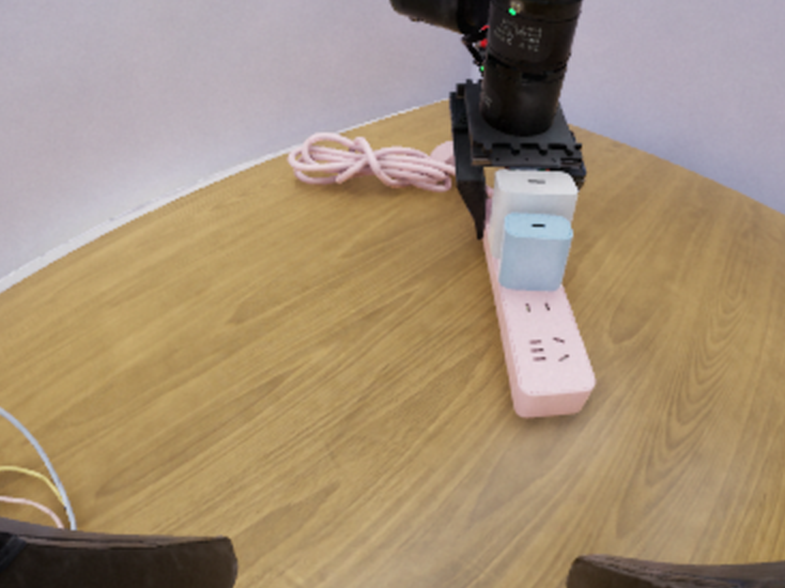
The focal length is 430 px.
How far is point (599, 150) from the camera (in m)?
0.547
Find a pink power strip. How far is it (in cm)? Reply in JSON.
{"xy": [555, 368], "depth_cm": 22.8}
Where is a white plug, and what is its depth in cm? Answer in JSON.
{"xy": [514, 189], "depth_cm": 27.3}
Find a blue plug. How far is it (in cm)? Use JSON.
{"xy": [535, 236], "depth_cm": 25.4}
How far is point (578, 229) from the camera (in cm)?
39.2
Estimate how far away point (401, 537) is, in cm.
17.9
